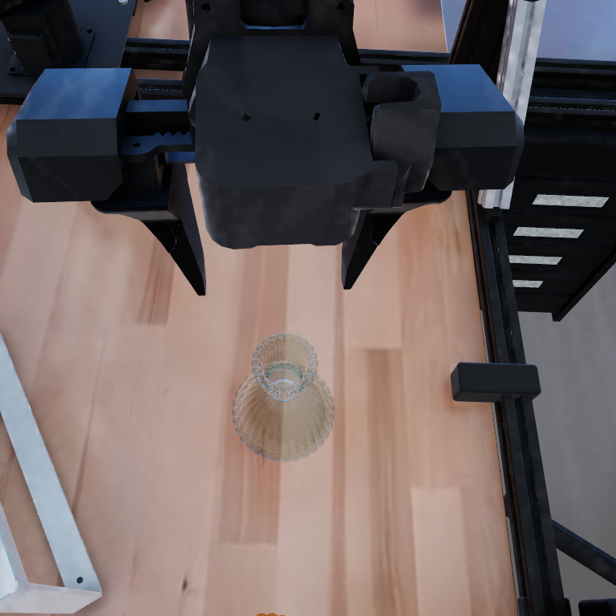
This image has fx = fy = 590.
Prompt: At what distance from the camera does pixel (372, 590) appear (inches)? No need to be exact. Format: JSON
Response: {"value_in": 14}

Prompt: which of the white perforated metal shelf located at (16, 400) and pixel (326, 69) does the camera see from farther away
Format: JSON
Response: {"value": "white perforated metal shelf located at (16, 400)"}

Prompt: How far is pixel (495, 379) from me, looking through this camera (inches)? No need to be exact. Format: JSON
Response: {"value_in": 16}

Prompt: In terms of depth, which comes first from the camera: pixel (337, 343) or pixel (558, 195)? Format: JSON
Response: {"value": "pixel (337, 343)"}

Prompt: I'm wondering how far the white perforated metal shelf located at (16, 400) is from pixel (372, 590). [inches] No need to be exact. Format: JSON
Response: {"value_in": 10}

Prompt: Estimate the distance between the camera and pixel (511, 376). [inches] No need to be exact. Format: JSON
Response: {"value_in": 16}

